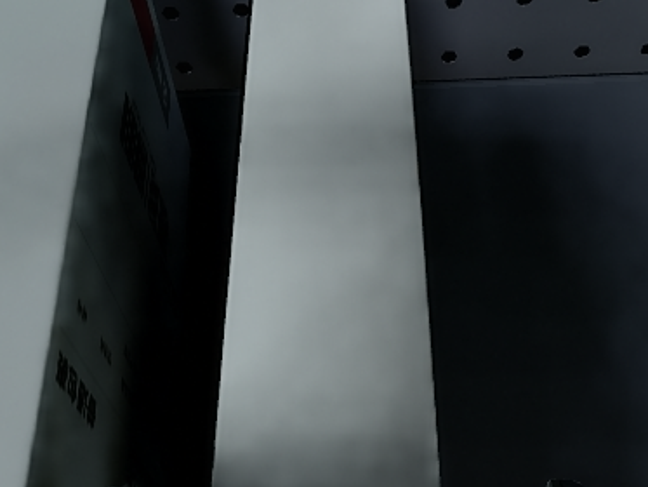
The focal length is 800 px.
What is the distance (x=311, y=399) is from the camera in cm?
11.6

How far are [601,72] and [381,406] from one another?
0.769 ft

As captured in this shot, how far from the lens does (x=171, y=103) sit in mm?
240

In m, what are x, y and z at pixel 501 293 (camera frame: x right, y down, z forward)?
(0.052, 0.015, 0.236)

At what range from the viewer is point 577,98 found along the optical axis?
277mm

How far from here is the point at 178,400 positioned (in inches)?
8.76

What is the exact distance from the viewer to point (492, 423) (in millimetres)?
214

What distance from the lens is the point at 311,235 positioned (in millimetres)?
131

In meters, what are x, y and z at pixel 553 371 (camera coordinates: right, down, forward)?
(0.063, 0.035, 0.221)

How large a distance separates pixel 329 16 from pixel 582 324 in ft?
0.399

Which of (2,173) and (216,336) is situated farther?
(216,336)

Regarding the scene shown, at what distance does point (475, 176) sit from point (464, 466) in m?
0.096

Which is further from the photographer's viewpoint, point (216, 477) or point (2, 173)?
point (2, 173)

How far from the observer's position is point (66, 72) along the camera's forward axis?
0.159 meters

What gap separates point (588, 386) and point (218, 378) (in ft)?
0.439

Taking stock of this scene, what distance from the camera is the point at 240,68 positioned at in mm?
306

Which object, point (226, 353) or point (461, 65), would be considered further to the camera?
point (461, 65)

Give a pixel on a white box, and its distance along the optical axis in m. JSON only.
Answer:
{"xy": [313, 119], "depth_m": 0.145}
